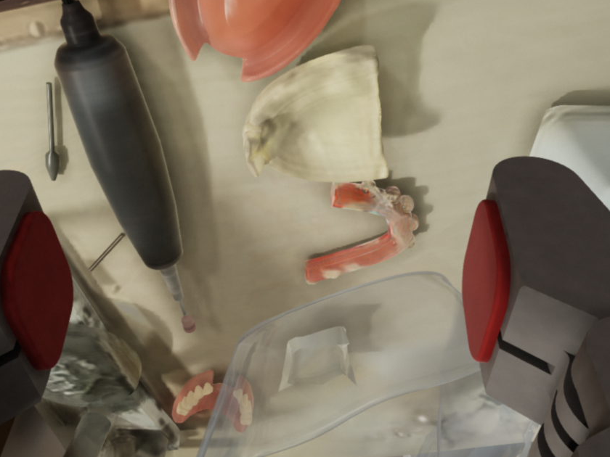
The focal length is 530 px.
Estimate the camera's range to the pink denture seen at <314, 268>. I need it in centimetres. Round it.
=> 28 centimetres
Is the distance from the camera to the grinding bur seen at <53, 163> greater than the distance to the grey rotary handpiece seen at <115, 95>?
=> yep
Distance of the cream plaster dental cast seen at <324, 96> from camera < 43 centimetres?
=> yep
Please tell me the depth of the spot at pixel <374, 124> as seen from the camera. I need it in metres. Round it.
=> 0.21 metres
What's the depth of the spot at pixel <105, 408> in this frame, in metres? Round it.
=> 0.34 metres
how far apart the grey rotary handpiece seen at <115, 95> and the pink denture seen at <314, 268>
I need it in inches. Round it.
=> 5 inches
